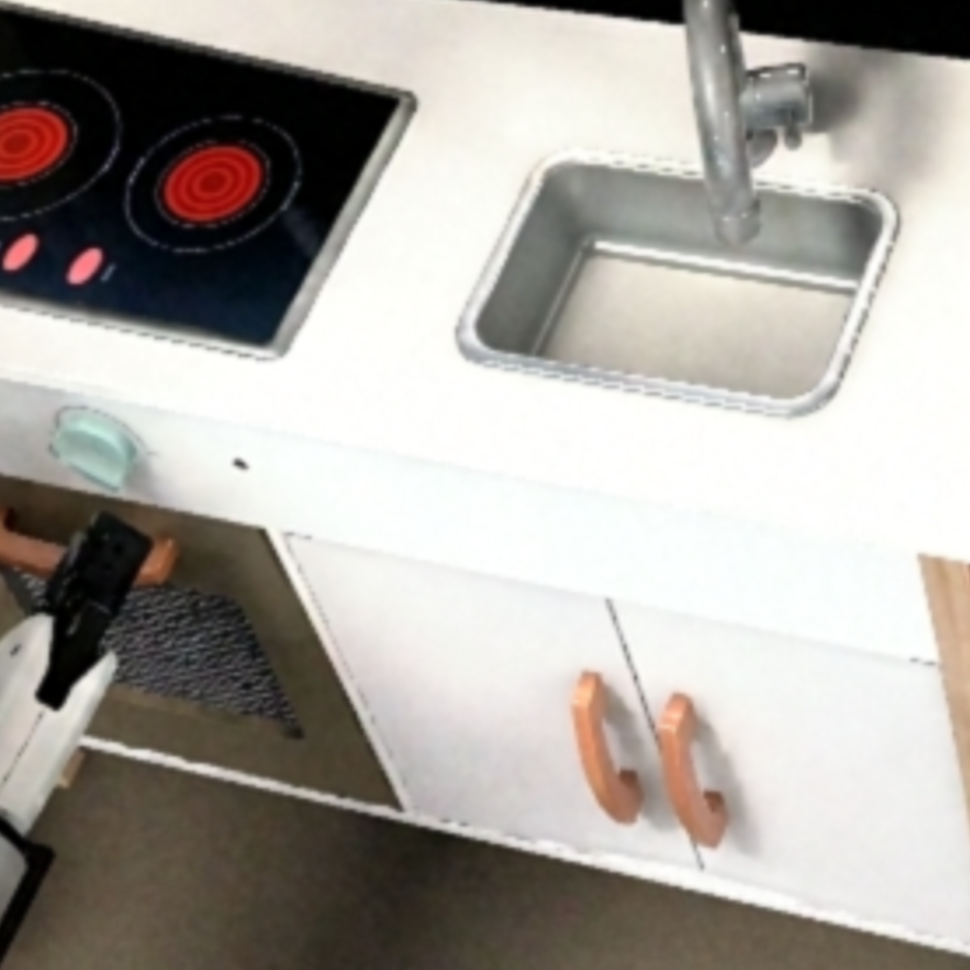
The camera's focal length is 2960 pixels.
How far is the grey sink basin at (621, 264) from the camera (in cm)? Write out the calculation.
Actual size ≈ 19.2 cm
Opposite edges: (493, 246), (868, 311)
Size in the image = √((868 - 493)² + (311 - 246)²) = 381 px
Depth = focal length × actual size / size in the image = 2960 × 19.2 / 381 = 149.2 cm
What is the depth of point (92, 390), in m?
1.443
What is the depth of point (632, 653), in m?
1.511
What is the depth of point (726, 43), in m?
1.312
